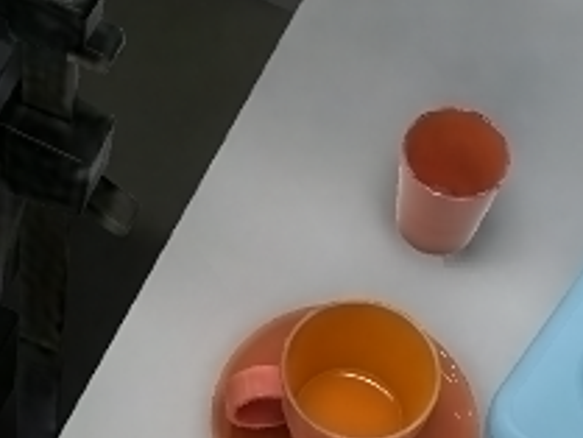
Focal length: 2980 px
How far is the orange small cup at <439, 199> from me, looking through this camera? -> Close to 1098 mm.
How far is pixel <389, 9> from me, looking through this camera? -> Close to 1198 mm.
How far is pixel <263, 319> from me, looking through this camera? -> Close to 1122 mm.
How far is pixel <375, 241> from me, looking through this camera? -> Close to 1144 mm.
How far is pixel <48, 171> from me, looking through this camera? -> Close to 1082 mm.
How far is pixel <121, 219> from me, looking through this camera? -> Close to 1108 mm.
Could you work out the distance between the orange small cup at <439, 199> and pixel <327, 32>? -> Around 120 mm, point to point.
